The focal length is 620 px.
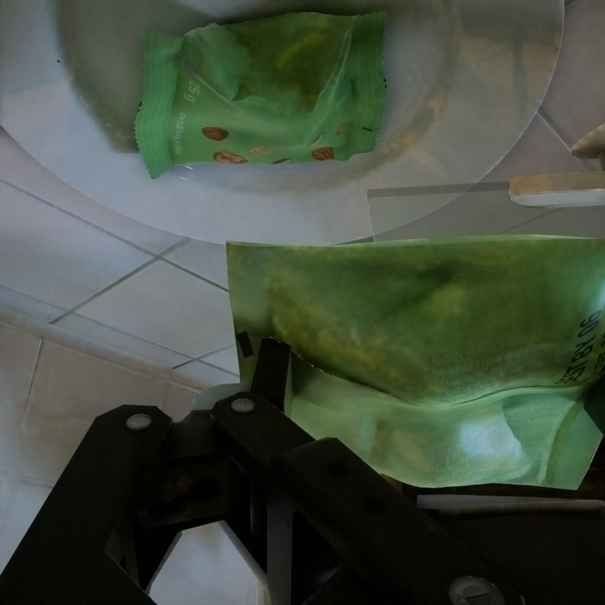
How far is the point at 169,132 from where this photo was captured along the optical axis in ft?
0.82

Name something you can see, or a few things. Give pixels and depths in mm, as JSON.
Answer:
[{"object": "green packet", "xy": [247, 98], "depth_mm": 206}]

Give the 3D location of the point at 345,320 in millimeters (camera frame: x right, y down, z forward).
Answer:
(9, 4, 135)

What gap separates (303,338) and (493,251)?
4.6 centimetres

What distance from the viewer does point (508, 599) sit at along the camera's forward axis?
0.234 ft

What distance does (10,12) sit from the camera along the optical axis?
0.691ft

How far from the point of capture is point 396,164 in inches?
10.74

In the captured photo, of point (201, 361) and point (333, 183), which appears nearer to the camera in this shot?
point (333, 183)

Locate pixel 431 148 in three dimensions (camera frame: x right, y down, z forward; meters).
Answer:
(0.054, -0.065, 0.261)

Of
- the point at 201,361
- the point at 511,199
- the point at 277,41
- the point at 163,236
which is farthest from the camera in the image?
the point at 201,361

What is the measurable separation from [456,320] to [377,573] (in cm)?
6.5

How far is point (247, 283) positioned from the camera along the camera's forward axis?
0.14 metres

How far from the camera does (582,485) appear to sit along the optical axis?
486mm

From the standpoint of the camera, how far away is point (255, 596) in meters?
0.54

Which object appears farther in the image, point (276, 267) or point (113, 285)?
point (113, 285)

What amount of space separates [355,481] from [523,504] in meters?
0.03

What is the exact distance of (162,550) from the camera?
11.3 cm

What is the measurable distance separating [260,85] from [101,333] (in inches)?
12.51
